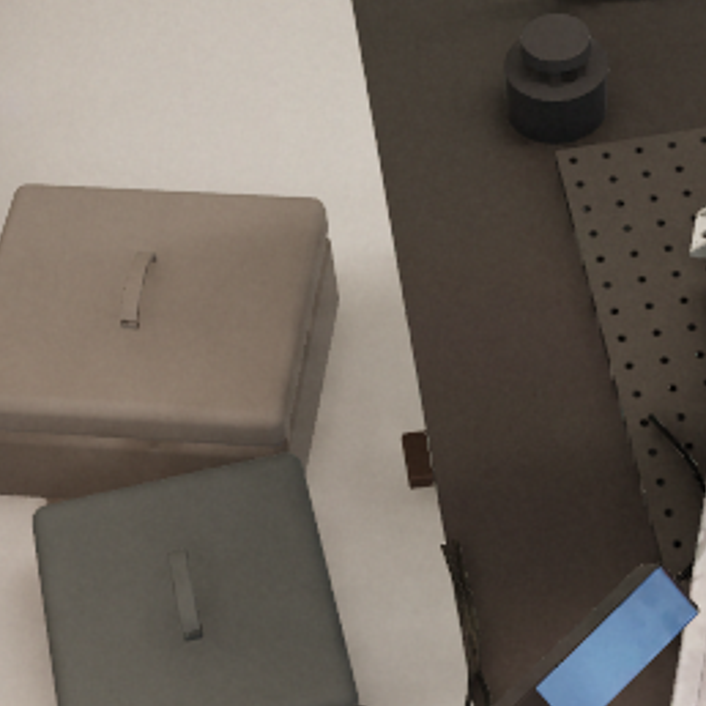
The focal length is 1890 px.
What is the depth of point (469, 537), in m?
1.273
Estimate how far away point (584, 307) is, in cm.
137.5
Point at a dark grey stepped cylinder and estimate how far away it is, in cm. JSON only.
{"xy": [562, 64], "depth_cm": 141.4}
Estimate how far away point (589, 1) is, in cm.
155.1
